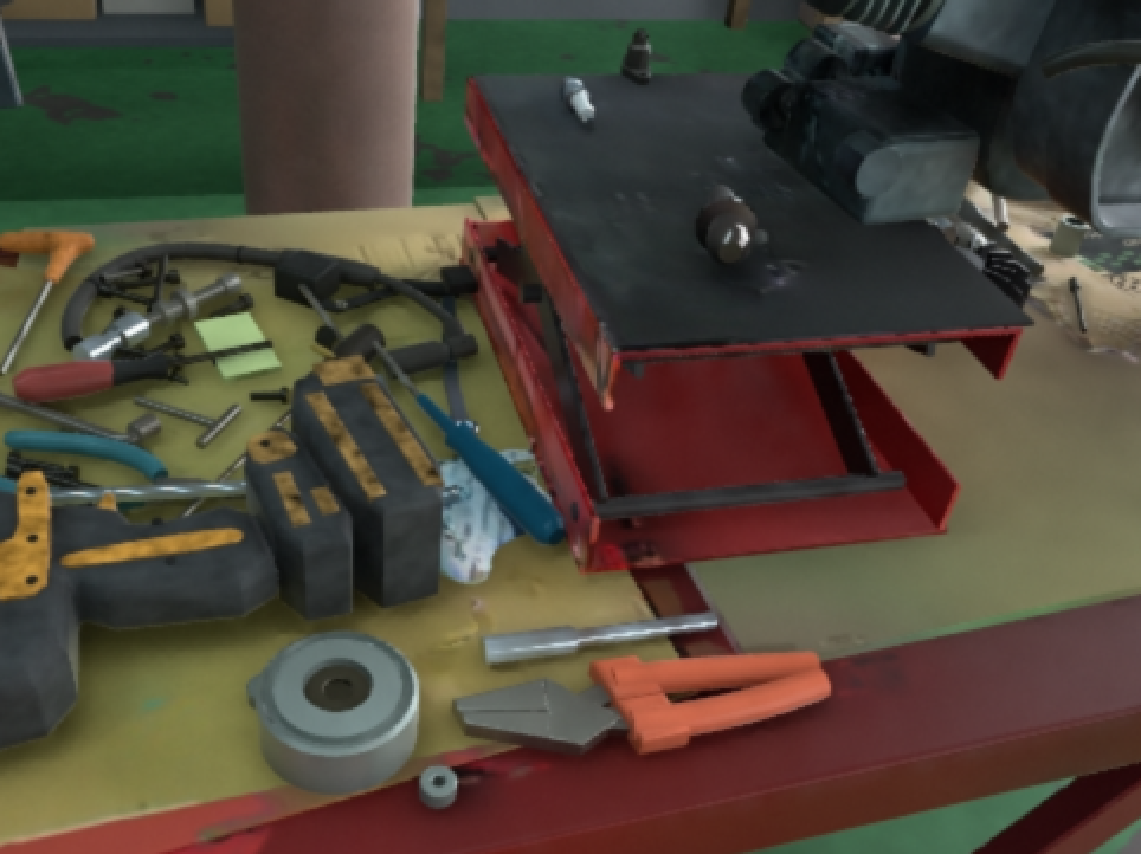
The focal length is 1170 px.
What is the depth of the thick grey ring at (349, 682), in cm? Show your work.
Real size ≈ 7.8 cm
Edges: (332, 632), (332, 794)
Size in the image = 794 − 632 = 162 px
Distance from the camera = focal length × real size / size in the image = 1170 × 7.8 / 162 = 56.3 cm
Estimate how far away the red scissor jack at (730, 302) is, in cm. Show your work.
Real size ≈ 31.5 cm
Edges: (485, 330), (984, 275)
Size in the image = √((984 − 485)² + (330 − 275)²) = 502 px
Distance from the camera = focal length × real size / size in the image = 1170 × 31.5 / 502 = 73.4 cm
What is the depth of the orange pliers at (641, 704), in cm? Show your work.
Real size ≈ 18.5 cm
Edges: (449, 711), (823, 698)
Size in the image = √((823 − 449)² + (711 − 698)²) = 374 px
Distance from the camera = focal length × real size / size in the image = 1170 × 18.5 / 374 = 57.9 cm
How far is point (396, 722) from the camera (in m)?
0.523
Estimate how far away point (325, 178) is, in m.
1.141
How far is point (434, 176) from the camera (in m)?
2.558
